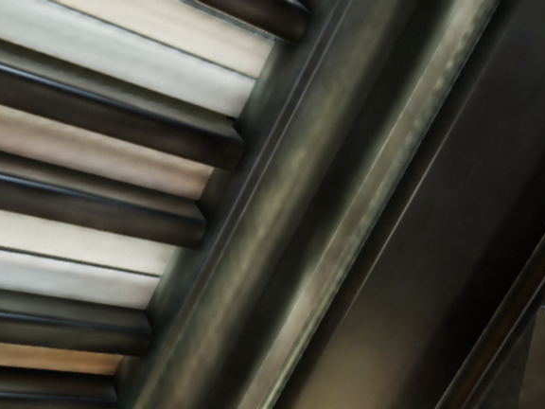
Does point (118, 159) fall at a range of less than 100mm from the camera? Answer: No.
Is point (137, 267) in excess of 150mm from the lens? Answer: Yes.
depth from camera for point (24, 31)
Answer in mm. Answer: 197
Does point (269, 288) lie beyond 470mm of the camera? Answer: No.
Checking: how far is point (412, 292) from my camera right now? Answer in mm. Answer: 187
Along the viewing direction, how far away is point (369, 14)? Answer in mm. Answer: 213
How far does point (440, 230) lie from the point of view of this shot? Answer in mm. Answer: 183
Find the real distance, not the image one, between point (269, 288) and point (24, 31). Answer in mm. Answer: 97
